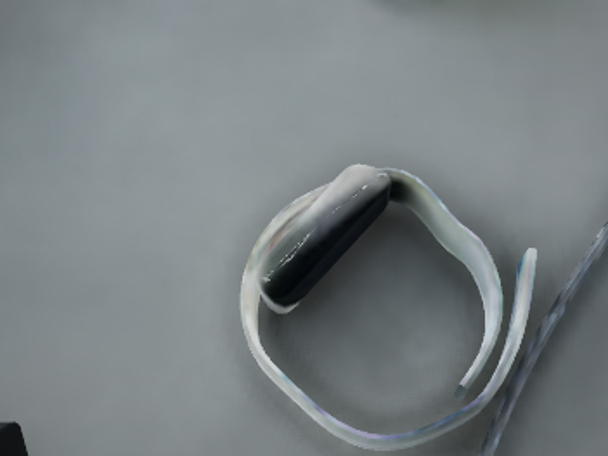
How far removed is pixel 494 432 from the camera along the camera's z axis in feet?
0.48

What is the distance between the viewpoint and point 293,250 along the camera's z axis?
15.5 cm

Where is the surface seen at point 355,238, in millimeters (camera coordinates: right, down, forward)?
(14, 3, 169)

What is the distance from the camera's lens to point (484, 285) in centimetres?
15.7

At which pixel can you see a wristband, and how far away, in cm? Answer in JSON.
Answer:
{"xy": [319, 217], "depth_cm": 15.8}

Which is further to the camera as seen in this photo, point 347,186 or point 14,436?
point 347,186

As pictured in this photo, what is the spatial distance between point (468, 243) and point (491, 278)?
11 millimetres

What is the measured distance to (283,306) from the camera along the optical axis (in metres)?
0.16

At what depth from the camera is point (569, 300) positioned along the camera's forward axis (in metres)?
0.16

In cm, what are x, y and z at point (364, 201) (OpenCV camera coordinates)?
(1.5, -0.6, 16.0)

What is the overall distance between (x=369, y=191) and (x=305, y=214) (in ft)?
0.06

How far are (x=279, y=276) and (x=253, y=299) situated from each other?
10 mm

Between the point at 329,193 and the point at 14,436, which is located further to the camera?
the point at 329,193

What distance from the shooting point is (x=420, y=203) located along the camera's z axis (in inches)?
6.59

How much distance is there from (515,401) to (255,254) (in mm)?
72

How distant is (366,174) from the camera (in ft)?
0.53

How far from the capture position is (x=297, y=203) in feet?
0.53

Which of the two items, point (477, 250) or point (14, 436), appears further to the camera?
point (477, 250)
